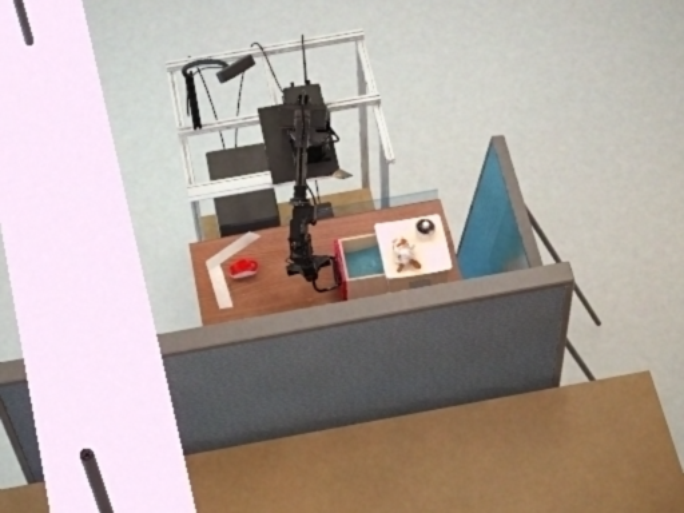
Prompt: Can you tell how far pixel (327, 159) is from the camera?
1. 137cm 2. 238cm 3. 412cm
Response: 3

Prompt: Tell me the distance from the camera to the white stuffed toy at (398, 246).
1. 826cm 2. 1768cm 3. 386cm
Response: 3

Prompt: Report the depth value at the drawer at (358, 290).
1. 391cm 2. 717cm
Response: 1

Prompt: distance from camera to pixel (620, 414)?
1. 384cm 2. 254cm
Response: 1

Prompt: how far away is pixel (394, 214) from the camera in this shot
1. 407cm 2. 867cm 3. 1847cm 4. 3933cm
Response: 1

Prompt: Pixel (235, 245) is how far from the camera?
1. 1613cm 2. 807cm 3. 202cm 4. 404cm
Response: 4

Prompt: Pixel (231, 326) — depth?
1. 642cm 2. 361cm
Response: 2

